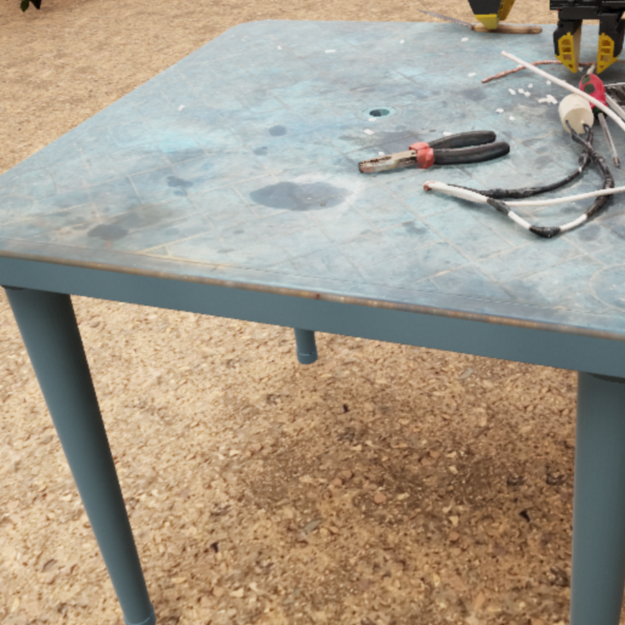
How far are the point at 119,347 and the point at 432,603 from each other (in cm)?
100.3

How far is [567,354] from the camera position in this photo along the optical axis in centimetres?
60.3

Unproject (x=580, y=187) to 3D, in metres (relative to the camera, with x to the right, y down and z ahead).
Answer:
(0.270, -0.126, 0.765)

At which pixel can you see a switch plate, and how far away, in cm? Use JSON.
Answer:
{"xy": [621, 98], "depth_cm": 92.4}

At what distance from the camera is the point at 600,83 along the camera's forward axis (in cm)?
91.5

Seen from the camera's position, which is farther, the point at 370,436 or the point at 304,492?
the point at 370,436

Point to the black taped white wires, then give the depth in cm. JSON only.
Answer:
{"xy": [499, 194], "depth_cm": 75.7}

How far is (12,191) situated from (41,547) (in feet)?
2.598

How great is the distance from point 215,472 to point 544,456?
63.3 cm

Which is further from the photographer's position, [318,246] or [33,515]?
[33,515]

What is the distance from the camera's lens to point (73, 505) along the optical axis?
1518 millimetres

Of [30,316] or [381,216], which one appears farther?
[30,316]

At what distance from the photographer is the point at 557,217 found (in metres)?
0.722

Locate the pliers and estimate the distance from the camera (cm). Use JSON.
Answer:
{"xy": [464, 142], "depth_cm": 85.8}

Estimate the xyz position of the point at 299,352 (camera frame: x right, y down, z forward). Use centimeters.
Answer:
(-2.9, 8.9, 176.3)

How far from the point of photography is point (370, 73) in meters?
1.105

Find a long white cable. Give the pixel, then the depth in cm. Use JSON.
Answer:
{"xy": [561, 199], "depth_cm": 71.1}

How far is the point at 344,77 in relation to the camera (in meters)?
1.104

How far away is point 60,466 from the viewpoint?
1.606 metres

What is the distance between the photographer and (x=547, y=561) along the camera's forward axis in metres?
1.287

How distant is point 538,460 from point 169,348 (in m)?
0.896
